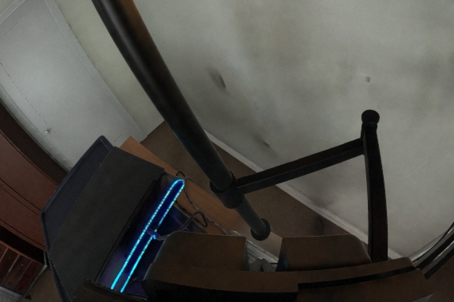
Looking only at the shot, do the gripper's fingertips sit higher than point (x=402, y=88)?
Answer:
No.
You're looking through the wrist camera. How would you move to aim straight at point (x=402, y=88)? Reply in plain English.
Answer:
Getting the TCP in line with point (x=402, y=88) takes 30 cm right and 11 cm up.
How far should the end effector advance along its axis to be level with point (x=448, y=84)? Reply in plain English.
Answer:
Along the tool axis, point (x=448, y=84) sits beyond the tool tip by 21 cm.
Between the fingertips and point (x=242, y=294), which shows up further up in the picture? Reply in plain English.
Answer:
In the picture, the fingertips appear further up.
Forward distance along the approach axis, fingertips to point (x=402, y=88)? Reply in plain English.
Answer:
Along where the gripper points, the separation between its tips and point (x=402, y=88) is 30 cm.
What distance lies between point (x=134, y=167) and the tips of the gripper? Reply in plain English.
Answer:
Distance from the claw tips to point (x=134, y=167) is estimated at 38 cm.
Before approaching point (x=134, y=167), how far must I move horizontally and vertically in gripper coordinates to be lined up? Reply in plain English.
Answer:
The alignment correction needed for point (x=134, y=167) in the gripper's own frame is 27 cm left and 6 cm down.
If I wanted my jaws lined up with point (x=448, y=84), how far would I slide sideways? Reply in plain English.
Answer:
The side-to-side move that centers the gripper on point (x=448, y=84) is 35 cm right.
